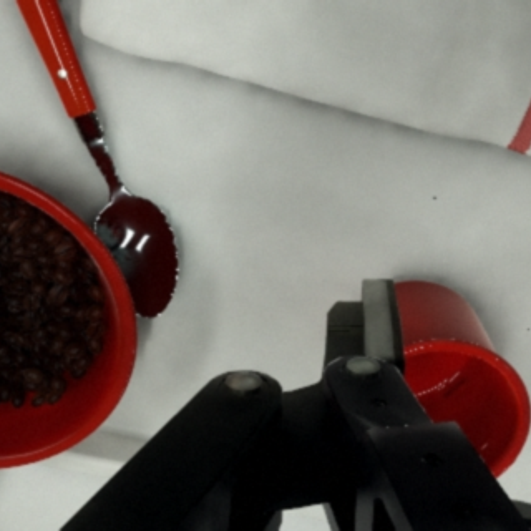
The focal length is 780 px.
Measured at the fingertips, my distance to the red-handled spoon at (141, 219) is 0.266 meters.
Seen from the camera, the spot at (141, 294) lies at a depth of 0.402 meters.
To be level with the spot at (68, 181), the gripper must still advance 0.224 meters.
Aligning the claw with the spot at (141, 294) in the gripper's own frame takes 0.130 meters to the left and 0.091 meters down.
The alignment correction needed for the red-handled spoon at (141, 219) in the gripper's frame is 0.130 meters to the left and 0.055 meters down.
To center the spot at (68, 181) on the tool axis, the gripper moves 0.166 meters to the left and 0.035 meters down.
